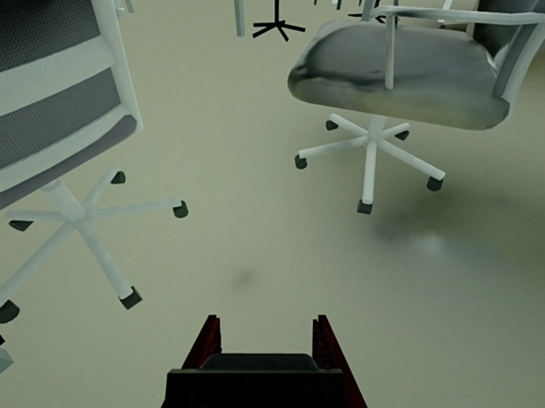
the surface at 103,72 camera distance ... 525 mm
the office chair at pixel 465,83 depth ... 718 mm
the surface at 361,139 z-depth ... 1102 mm
camera depth of the surface at 209,383 ... 41 mm
the surface at 86,17 depth ... 444 mm
